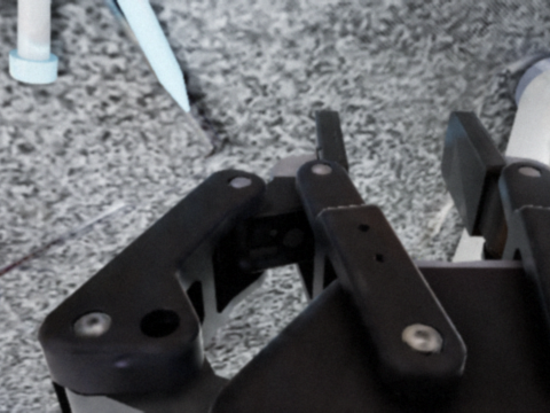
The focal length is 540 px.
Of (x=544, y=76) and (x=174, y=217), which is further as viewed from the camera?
(x=544, y=76)

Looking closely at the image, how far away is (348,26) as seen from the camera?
30.8 cm

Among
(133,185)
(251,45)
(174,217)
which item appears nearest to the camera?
(174,217)

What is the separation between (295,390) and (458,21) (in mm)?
297

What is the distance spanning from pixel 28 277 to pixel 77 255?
3.6cm

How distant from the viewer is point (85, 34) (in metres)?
0.29

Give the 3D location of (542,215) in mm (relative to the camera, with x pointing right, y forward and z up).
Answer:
(50, 100, -2)

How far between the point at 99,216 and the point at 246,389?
0.967ft

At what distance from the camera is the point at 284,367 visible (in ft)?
0.26

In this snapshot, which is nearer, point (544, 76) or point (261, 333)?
point (544, 76)

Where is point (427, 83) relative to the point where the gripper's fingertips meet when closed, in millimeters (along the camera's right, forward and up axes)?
(60, 169, 57)

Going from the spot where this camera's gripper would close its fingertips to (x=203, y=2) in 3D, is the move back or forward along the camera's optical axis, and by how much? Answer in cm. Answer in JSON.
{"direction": "forward", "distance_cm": 11.9}

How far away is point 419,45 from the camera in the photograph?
1.056ft

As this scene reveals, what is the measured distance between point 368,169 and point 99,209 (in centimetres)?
17.7

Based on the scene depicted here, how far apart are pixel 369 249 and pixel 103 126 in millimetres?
258

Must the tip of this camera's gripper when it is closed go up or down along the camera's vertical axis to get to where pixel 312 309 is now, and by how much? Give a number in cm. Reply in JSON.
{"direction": "down", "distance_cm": 3.8}

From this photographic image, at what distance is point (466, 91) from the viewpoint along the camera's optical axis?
0.34 meters

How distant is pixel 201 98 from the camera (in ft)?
1.04

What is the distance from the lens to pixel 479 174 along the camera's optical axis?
135 millimetres

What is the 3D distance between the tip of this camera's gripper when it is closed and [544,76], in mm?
206

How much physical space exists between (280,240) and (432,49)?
0.25 meters

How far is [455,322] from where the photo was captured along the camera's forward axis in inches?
3.37

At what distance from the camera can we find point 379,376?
7.6 centimetres

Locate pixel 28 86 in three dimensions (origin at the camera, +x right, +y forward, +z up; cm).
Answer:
(-13.1, 29.6, 6.4)

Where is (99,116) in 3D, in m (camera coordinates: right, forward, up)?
(-0.099, 0.312, 0.051)

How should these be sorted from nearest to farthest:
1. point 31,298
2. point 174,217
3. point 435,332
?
point 435,332 → point 174,217 → point 31,298

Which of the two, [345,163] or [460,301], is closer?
[460,301]
